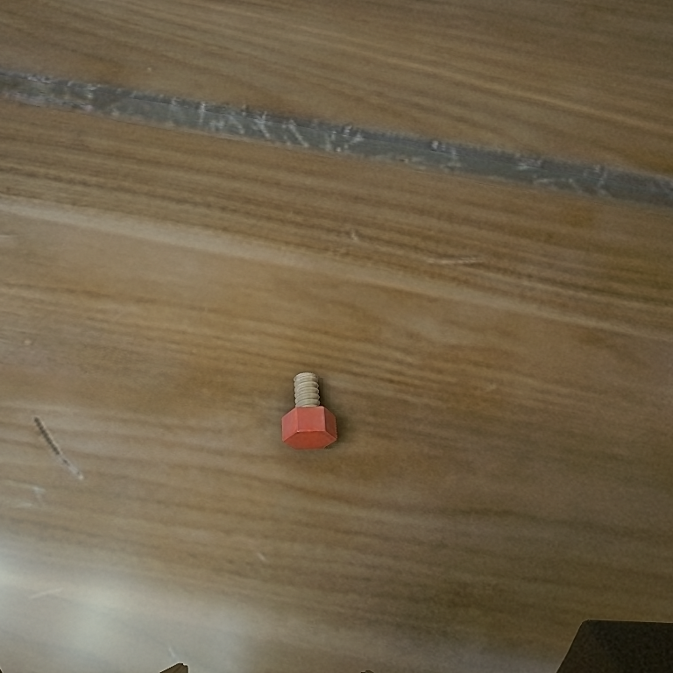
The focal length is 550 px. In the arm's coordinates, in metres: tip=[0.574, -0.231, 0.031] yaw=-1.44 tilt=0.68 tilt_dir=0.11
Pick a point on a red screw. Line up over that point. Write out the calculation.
Red screw: pixel (297, 434)
Where the gripper would land: (273, 622)
Offset right in the image ≈ 0.006 m
Offset up in the image ≈ 0.078 m
Image right, in the arm's axes = (cos(yaw), sin(yaw)) = (cos(-1.44), sin(-1.44)) = (0.130, -0.991)
Image up, in the arm's axes = (-sin(yaw), cos(yaw)) = (0.991, 0.130)
Move = offset right × image right + offset up × image up = 0.006 × (0.130, -0.991) + 0.078 × (0.991, 0.130) = (0.078, 0.004) m
Goal = tip + move = (0.574, -0.231) + (0.078, 0.004) = (0.652, -0.227) m
Distance to move = √(0.078² + 0.004²) = 0.078 m
Lined up to begin with (within 0.02 m)? 0.078 ≥ 0.02, so no
